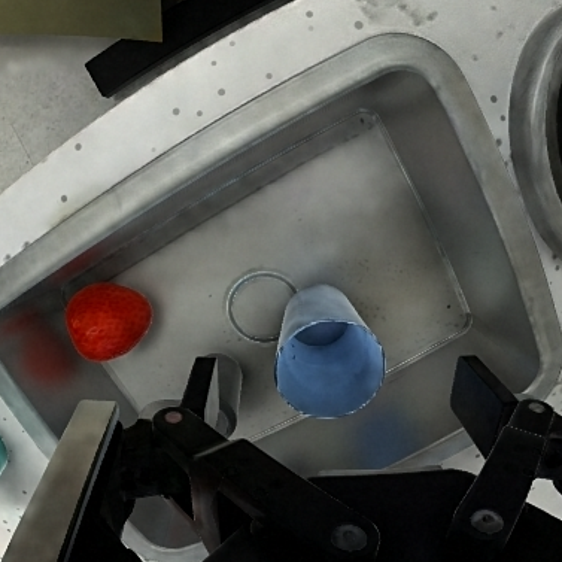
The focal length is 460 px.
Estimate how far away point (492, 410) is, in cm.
12.3
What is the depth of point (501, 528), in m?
0.064
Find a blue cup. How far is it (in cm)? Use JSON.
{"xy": [316, 346], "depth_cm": 25.5}
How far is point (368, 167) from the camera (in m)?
0.230
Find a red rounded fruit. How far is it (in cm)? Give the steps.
Position in the image: (108, 312)
Edges: (98, 283), (122, 356)
Apparent size = sqrt((122 - 98)^2 + (356 - 283)^2) = 77 px
Real size: about 4.0 cm
Distance = focal length * real size / apparent size = 460 * 4.0 / 77 = 23.9 cm
